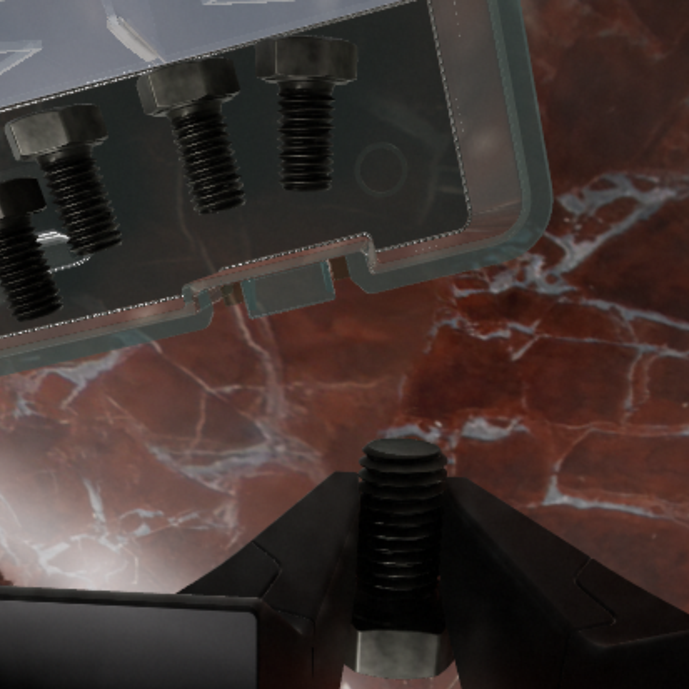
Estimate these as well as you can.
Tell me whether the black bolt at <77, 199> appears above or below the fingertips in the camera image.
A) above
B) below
A)
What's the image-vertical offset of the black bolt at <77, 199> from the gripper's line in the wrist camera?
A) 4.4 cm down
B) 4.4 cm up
B)
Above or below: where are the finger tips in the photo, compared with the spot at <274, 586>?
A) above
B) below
A)
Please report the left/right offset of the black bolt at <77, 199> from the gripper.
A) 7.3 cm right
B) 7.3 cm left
B)
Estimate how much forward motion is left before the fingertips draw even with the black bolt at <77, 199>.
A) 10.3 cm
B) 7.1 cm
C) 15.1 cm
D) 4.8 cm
B)
